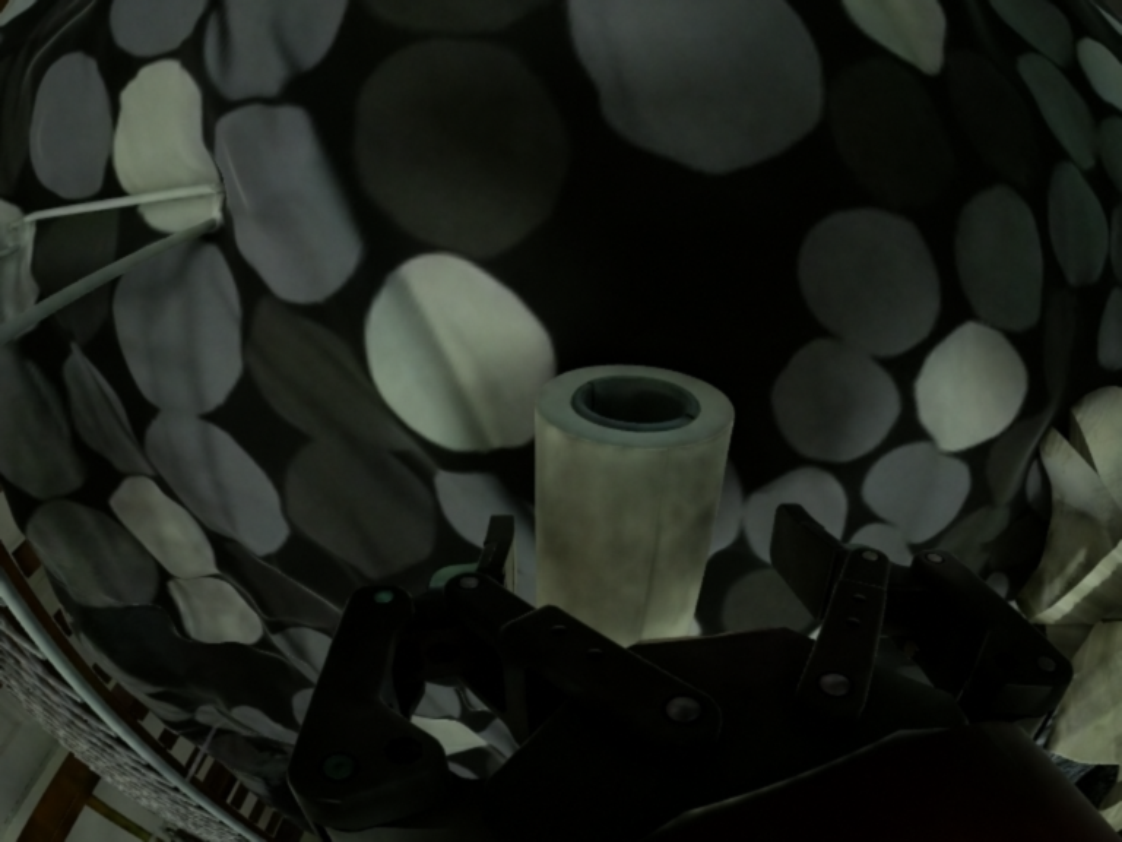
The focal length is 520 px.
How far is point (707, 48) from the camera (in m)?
0.131
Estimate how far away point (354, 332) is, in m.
0.176
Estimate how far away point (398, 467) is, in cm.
23.8
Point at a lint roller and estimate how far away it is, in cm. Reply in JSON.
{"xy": [656, 477], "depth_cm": 13.1}
